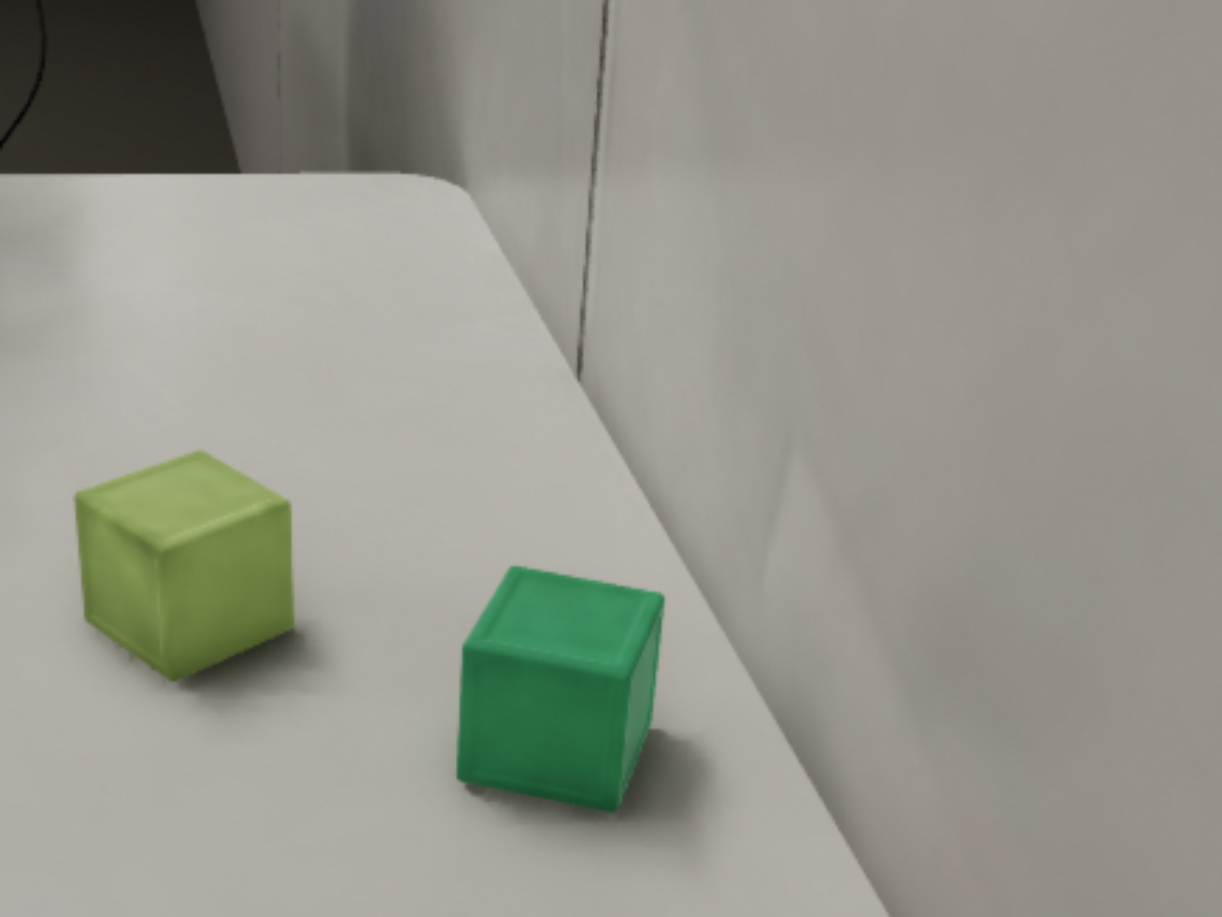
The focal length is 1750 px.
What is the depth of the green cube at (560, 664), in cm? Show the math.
True size ≈ 7.4 cm
Opposite edges: (535, 796), (577, 578)
Size in pixels = √((577 − 535)² + (796 − 578)²) = 222 px
Depth = focal length × true size ÷ size in pixels = 1750 × 7.4 ÷ 222 = 58.3 cm
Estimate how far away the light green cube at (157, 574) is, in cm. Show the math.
True size ≈ 8.0 cm
Opposite edges: (84, 599), (291, 531)
Size in pixels = √((291 − 84)² + (599 − 531)²) = 218 px
Depth = focal length × true size ÷ size in pixels = 1750 × 8.0 ÷ 218 = 64.2 cm
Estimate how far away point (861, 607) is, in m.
0.554
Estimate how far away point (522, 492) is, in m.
0.759
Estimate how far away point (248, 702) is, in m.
0.606
